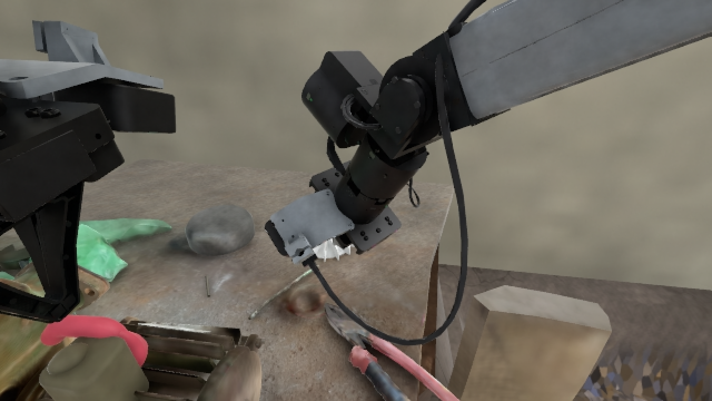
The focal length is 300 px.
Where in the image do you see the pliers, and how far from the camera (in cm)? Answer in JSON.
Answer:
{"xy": [343, 323], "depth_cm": 38.2}

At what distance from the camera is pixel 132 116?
0.508 feet

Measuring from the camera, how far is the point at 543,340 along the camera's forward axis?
2.194 ft

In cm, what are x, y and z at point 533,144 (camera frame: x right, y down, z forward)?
(88.9, -28.2, 151.2)

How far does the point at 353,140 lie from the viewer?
0.938 ft

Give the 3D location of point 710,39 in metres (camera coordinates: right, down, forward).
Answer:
(1.438, -0.652, 1.224)

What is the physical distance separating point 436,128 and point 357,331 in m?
0.276

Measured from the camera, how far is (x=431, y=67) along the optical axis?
184mm

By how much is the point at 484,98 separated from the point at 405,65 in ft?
0.183

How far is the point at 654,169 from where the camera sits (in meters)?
1.502

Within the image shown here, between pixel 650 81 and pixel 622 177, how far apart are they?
464 millimetres

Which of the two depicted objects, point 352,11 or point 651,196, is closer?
point 352,11

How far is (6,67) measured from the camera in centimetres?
12.9

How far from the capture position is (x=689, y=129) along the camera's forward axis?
54.93 inches

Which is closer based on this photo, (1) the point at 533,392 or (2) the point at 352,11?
(1) the point at 533,392

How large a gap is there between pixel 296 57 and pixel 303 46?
0.060 m

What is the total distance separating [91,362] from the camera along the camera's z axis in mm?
171
